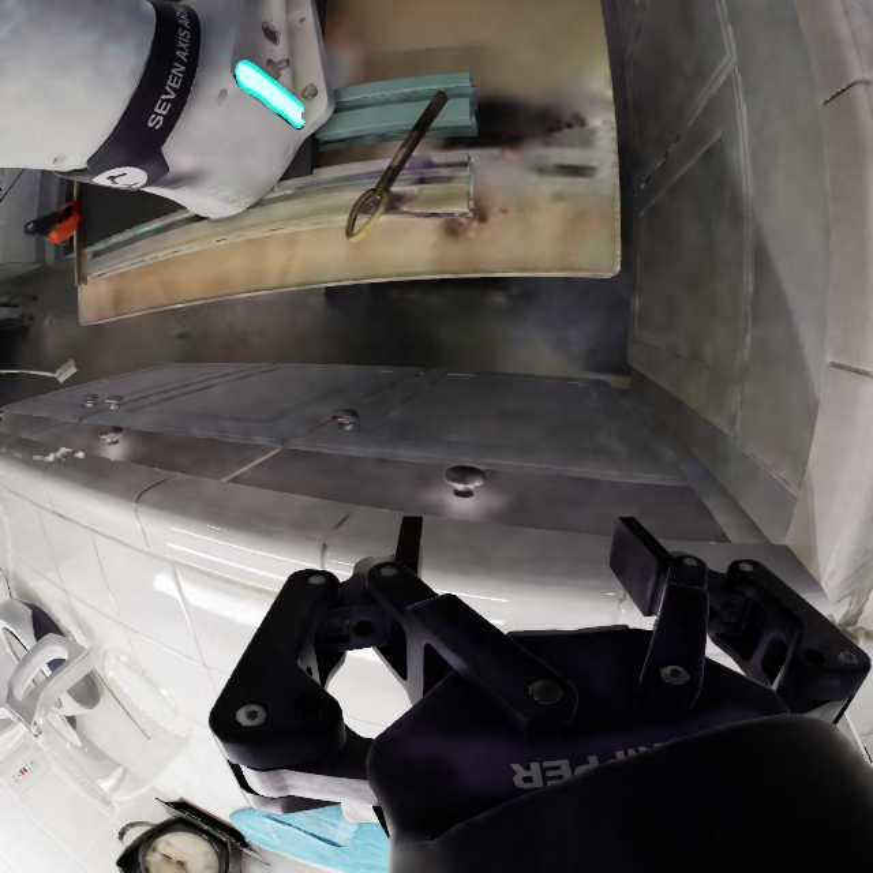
Query: On which side, left or right, of the fingers is the clear glass carafe located at column 78, row 704?
Result: left
Query: left/right + up/down from the gripper's centerline to point column 274, row 165
(Unit: m)
Result: 0.147 metres left and 0.202 metres up
Query: Do I correct left or right to get aligned with point column 626, row 463?
Result: right
Query: Sideways adjustment for point column 733, row 516, in m?
Result: 0.231 metres right
Query: How far ahead, along the approach direction, is the clear glass carafe located at column 78, row 704 from the gripper fingers, in m?
Result: 0.032 metres
